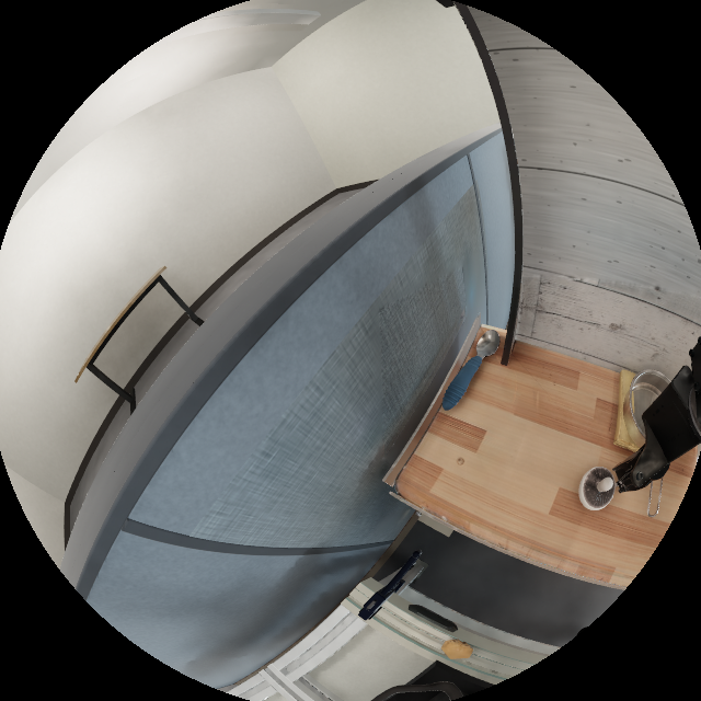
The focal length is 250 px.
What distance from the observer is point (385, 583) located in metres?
0.268

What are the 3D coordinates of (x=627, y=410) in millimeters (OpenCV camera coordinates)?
(307, 66, 149)

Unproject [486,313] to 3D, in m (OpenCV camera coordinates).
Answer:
(0.325, -0.087, 0.534)

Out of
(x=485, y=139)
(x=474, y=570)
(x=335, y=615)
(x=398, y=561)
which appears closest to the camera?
(x=335, y=615)

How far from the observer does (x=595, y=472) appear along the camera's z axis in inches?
5.52

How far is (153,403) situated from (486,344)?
0.370 meters

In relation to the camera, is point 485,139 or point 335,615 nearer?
point 335,615

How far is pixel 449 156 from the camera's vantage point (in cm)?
24.5

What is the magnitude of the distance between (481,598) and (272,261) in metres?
0.871

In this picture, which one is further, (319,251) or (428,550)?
(428,550)

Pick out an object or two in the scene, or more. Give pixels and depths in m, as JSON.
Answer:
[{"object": "yellow folded cloth", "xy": [624, 375], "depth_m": 0.178}, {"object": "spoon", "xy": [454, 390], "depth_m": 0.281}]

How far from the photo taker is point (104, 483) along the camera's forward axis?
0.314 feet

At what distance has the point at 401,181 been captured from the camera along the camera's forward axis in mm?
211

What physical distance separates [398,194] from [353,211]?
4.6 cm

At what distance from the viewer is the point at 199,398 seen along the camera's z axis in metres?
0.118

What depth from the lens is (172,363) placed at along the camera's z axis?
14.6 cm

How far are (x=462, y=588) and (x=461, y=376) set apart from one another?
657 mm

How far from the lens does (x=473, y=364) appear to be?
0.952 feet
